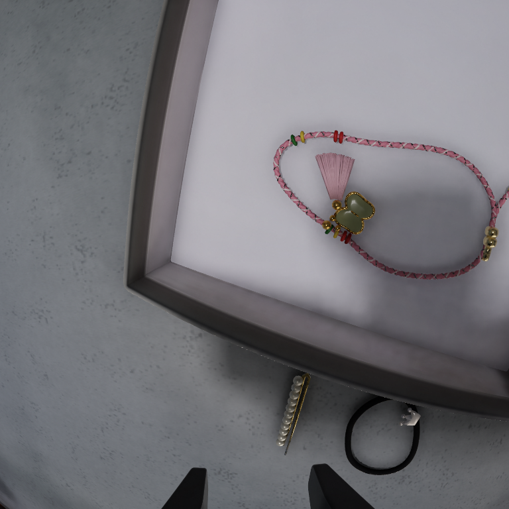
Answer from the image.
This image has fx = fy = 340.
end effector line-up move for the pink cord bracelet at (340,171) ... Right by 3.7 cm, then up by 8.5 cm
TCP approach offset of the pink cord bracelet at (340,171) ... 7.0 cm
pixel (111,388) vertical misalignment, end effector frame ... Down by 6.7 cm
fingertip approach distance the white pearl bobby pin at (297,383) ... 8.7 cm
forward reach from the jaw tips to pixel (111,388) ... 14.2 cm
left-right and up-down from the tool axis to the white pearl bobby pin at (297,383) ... Right by 2.8 cm, then down by 2.3 cm
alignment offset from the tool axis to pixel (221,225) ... Left by 1.3 cm, then up by 6.0 cm
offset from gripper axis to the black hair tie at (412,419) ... Right by 9.0 cm, then down by 3.9 cm
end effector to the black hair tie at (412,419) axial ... 6.4 cm
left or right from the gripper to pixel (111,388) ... Left
